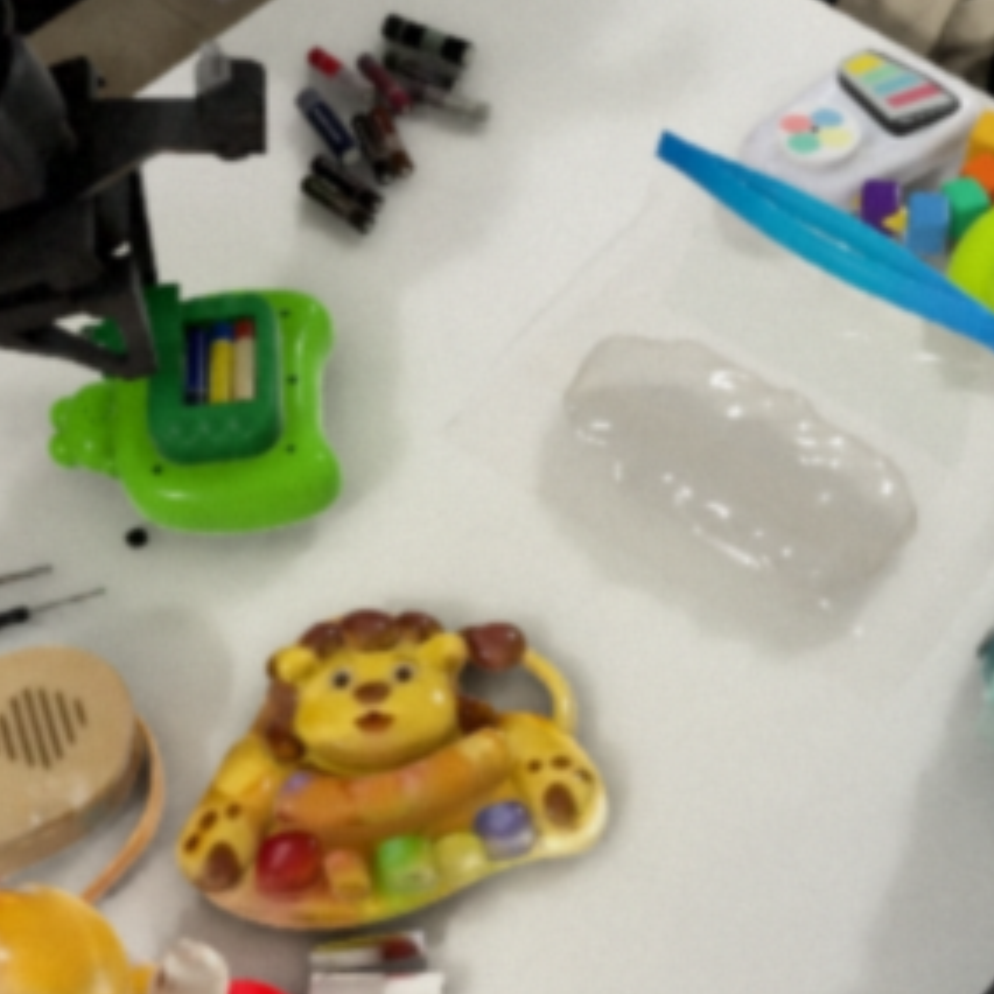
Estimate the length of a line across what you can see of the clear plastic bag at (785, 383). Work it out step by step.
Real size ≈ 17.1 cm
Edge pixels: (665, 577), (879, 234)
Size in the image = √((879 − 665)² + (577 − 234)²) = 404 px
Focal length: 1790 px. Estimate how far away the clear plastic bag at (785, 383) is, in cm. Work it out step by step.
Depth = focal length × real size / size in the image = 1790 × 17.1 / 404 = 75.8 cm
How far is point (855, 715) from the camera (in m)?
0.732
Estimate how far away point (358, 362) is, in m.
0.833
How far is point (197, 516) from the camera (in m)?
0.756
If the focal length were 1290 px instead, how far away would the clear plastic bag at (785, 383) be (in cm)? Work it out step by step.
Depth = focal length × real size / size in the image = 1290 × 17.1 / 404 = 54.6 cm
